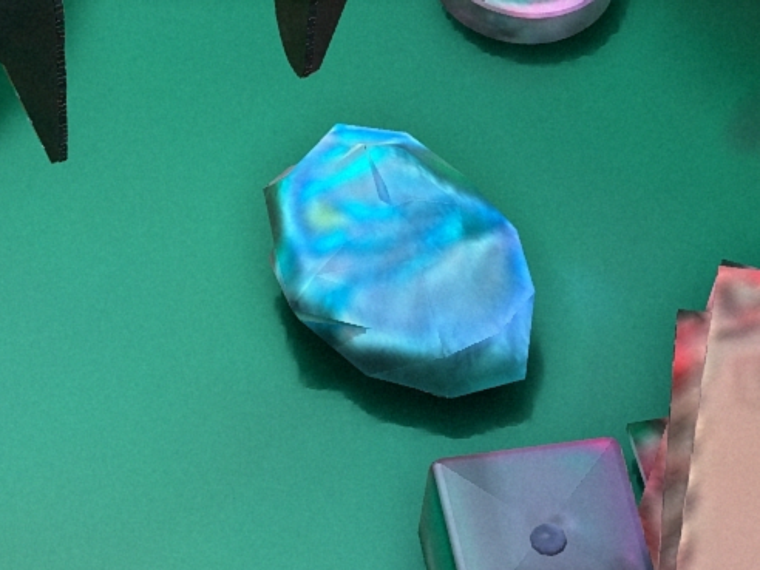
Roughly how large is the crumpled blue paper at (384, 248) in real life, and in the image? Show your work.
True span ≈ 5.2 cm
Endpoints: (300, 160), (510, 382)
Apparent span = √((510 - 300)² + (382 - 160)²) = 306 px
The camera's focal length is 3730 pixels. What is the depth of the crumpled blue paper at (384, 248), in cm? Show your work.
Depth = focal length · true span / apparent span = 3730 · 5.2 / 306 = 63.4 cm
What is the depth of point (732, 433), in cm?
59.9
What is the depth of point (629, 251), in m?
0.644
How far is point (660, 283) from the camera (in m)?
0.641
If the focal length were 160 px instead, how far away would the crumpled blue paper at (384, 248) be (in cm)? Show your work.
Depth = focal length · true span / apparent span = 160 · 5.2 / 306 = 2.7 cm
